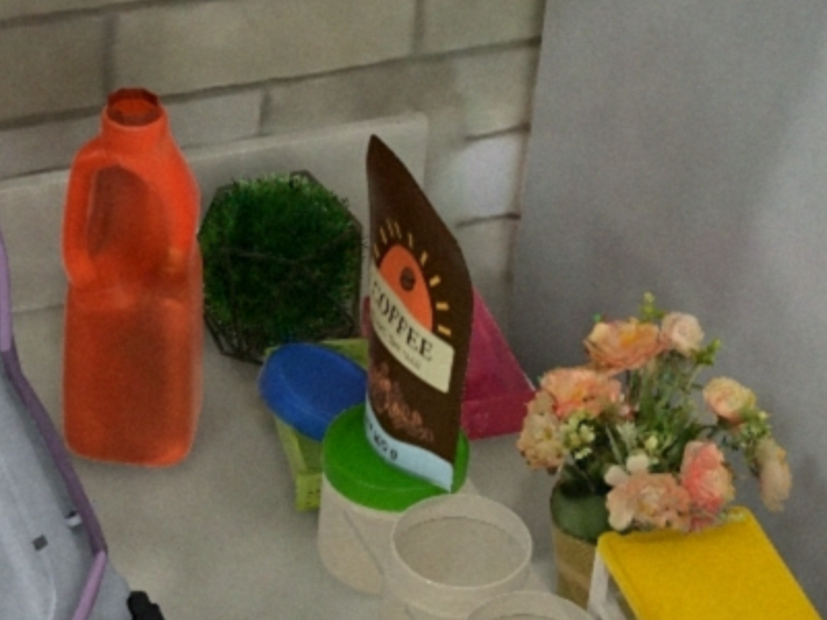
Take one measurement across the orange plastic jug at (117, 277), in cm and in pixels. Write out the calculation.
Physical size ≈ 8.1 cm
Opposite edges: (68, 277), (202, 277)
Size in the image = 202 - 68 = 134 px
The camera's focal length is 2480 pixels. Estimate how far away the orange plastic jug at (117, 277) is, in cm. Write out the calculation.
Distance = focal length * physical size / size in the image = 2480 * 8.1 / 134 = 149.9 cm
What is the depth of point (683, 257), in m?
1.535
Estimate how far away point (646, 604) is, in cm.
128.2
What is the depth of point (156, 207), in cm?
142.2
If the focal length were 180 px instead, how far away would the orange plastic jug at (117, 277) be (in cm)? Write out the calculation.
Distance = focal length * physical size / size in the image = 180 * 8.1 / 134 = 10.9 cm
